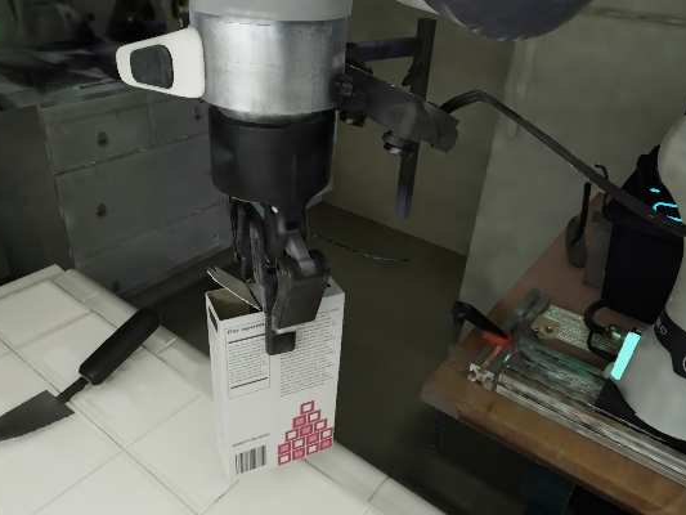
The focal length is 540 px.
Of the black handled cake server at 124,339 and the point at 604,117, which has the smaller depth? Answer: That would be the black handled cake server at 124,339.
Estimate the distance between the camera and the point at 602,130. Round it. Answer: 148 cm.
What's the length of the vector from the point at 48,255 to the black handled cake server at 124,339? Round it. Answer: That's roughly 167 cm.
Which object lies further away from the lens, the point at 59,273 or the point at 104,140? Answer: Probably the point at 104,140.
Compute the depth of the point at 382,310 in camera coordinates. Round it. Answer: Looks like 232 cm.
